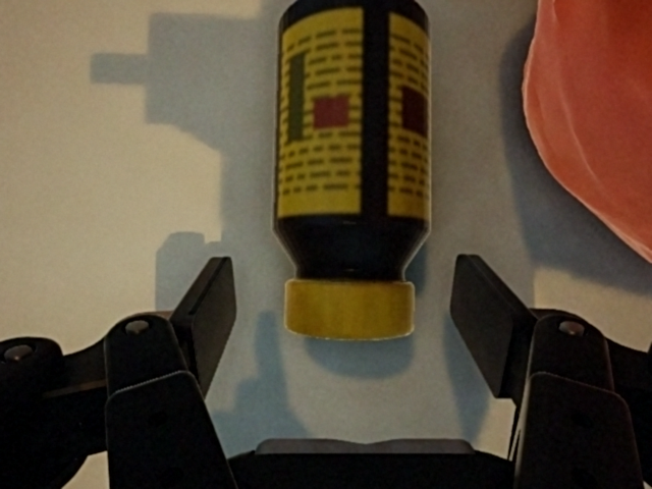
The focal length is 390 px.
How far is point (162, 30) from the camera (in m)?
0.16
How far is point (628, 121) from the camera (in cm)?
9.0
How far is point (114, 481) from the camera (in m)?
0.04
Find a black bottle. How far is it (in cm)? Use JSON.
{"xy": [341, 103], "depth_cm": 10.7}
